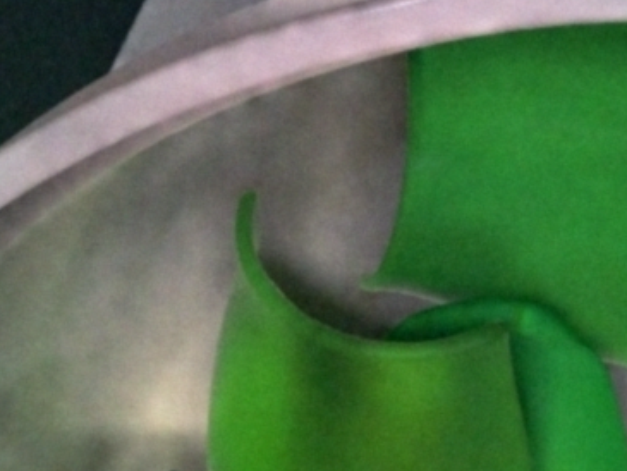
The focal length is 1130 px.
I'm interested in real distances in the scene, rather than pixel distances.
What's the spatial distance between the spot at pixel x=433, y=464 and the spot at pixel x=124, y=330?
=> about 1.5 inches
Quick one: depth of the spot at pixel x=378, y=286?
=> about 3.8 inches
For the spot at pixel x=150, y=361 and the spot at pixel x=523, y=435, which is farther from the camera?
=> the spot at pixel x=150, y=361
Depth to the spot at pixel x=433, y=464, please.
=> about 3.5 inches
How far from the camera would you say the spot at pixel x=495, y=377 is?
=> about 3.4 inches
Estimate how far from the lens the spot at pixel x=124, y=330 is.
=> about 4.5 inches
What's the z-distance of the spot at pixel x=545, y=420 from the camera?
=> about 3.8 inches
